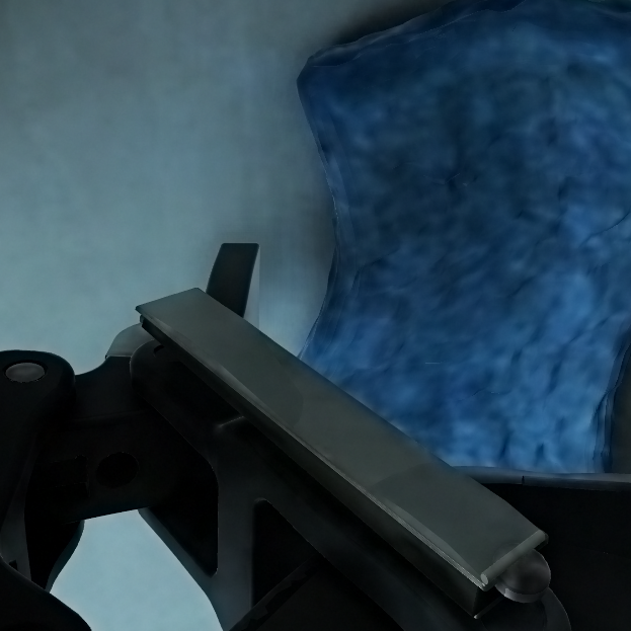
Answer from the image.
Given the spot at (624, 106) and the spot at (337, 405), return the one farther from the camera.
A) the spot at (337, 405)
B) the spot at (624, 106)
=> B
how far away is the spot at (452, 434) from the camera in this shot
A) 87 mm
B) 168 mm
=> B
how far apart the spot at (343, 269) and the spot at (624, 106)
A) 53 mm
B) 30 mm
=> A
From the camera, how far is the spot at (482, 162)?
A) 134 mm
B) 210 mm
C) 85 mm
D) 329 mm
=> A
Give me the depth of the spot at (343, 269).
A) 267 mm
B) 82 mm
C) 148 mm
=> C
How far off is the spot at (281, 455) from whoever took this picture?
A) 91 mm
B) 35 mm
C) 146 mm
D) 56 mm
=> A
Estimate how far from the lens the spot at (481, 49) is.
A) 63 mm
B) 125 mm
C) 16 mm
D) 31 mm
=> B
